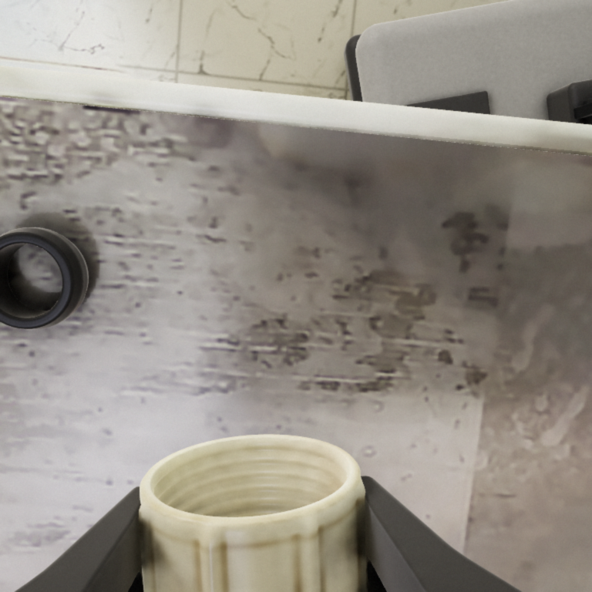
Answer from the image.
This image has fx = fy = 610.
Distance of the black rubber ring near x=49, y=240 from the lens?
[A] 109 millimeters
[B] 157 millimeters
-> B
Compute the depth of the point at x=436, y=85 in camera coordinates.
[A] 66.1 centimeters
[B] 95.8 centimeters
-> B
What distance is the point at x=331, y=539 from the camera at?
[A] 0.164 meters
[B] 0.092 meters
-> B
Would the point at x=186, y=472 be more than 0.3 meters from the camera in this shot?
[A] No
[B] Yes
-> A
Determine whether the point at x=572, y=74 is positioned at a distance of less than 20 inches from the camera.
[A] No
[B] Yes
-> A
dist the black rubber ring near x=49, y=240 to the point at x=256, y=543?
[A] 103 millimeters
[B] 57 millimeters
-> A
